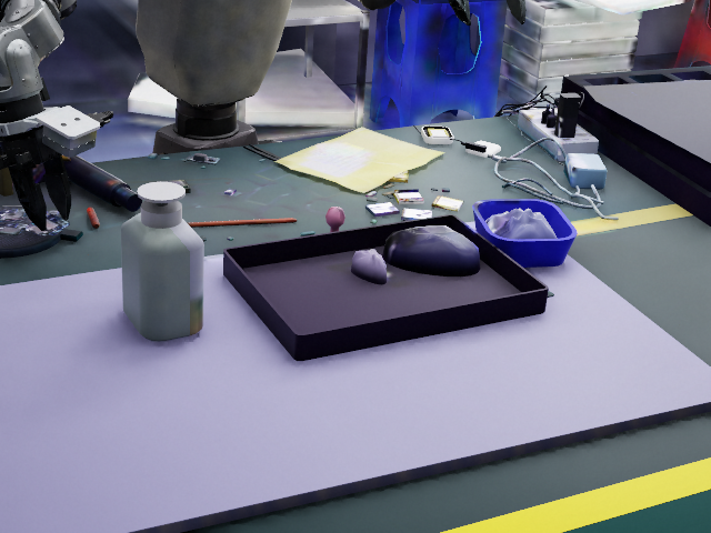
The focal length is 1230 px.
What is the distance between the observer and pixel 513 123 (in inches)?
71.17

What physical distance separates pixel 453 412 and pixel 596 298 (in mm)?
287

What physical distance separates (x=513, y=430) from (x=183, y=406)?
0.285 meters

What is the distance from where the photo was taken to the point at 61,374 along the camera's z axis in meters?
1.098

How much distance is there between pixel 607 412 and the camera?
109.5 cm

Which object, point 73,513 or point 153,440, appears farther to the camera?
point 153,440

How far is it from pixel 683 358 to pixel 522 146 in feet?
1.966

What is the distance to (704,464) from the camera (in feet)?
3.448

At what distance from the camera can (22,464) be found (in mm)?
976

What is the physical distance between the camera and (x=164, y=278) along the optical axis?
1126mm

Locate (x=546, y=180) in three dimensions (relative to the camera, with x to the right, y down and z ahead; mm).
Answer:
(250, -113, 1615)

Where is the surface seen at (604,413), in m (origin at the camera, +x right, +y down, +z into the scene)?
(0.221, 0.131, 1.093)

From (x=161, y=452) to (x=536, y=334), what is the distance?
407mm

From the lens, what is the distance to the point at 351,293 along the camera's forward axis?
126.4cm

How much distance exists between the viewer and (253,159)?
5.317 ft

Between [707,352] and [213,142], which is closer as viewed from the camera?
[707,352]

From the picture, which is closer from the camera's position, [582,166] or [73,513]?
[73,513]
